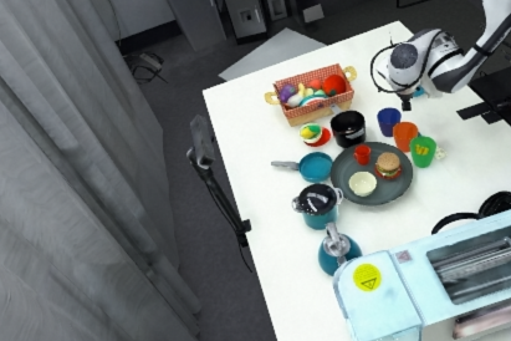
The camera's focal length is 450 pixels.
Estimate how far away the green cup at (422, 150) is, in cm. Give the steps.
True span ≈ 9.9 cm
Opposite edges: (422, 135), (422, 167)
Apparent span = 167 - 135 = 32 px
Depth = focal length * true span / apparent span = 450 * 9.9 / 32 = 139.2 cm
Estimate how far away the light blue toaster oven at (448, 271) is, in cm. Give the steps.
True span ≈ 25.4 cm
Opposite edges: (433, 226), (471, 339)
Apparent span = sqrt((471 - 433)^2 + (339 - 226)^2) = 119 px
Depth = focal length * true span / apparent span = 450 * 25.4 / 119 = 96.1 cm
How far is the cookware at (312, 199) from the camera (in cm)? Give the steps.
True span ≈ 11.0 cm
Opposite edges: (298, 199), (336, 199)
Apparent span = 336 - 298 = 38 px
Depth = focal length * true span / apparent span = 450 * 11.0 / 38 = 130.3 cm
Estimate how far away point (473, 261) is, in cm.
96.6
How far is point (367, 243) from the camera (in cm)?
125.3
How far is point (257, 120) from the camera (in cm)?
169.9
